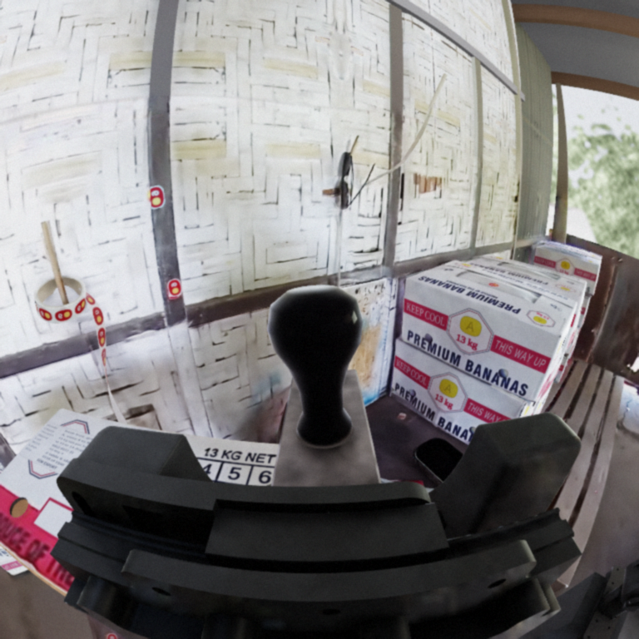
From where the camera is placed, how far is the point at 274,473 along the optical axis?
10.4 centimetres

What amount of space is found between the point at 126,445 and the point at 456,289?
936 mm

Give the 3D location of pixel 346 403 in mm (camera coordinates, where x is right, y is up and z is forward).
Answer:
(13, -41, 148)

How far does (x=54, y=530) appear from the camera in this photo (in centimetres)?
15.9

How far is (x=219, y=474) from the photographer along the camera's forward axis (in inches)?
9.99

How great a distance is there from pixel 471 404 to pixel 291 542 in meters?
0.986

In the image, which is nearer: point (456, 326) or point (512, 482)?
point (512, 482)

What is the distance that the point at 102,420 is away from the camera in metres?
0.309

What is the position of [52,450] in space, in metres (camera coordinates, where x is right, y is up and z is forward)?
(-0.313, -0.154, 0.247)

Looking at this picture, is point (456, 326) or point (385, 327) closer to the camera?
point (456, 326)

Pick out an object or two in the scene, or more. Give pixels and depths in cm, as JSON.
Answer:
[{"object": "stamp", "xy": [324, 429], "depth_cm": 11.7}, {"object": "banana carton", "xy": [521, 318], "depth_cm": 69.1}, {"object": "sticker roll", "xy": [65, 310], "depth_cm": 38.9}]

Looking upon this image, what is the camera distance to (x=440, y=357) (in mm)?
931

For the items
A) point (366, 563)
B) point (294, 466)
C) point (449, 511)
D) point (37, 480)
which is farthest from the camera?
point (37, 480)

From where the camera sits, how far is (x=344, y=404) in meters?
0.147

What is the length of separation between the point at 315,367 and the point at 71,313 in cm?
50.9

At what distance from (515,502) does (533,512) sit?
0.011 m

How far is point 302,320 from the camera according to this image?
0.098m

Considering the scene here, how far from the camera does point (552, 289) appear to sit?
886 mm
